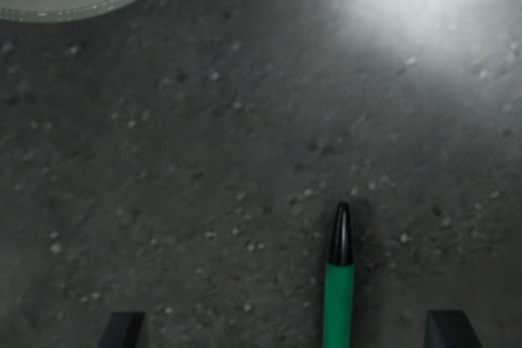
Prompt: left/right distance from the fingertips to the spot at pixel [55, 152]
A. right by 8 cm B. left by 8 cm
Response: B

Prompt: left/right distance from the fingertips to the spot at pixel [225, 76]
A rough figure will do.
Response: left by 2 cm

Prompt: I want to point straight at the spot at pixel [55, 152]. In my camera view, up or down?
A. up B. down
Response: A

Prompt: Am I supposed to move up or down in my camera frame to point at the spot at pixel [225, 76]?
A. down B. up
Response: B

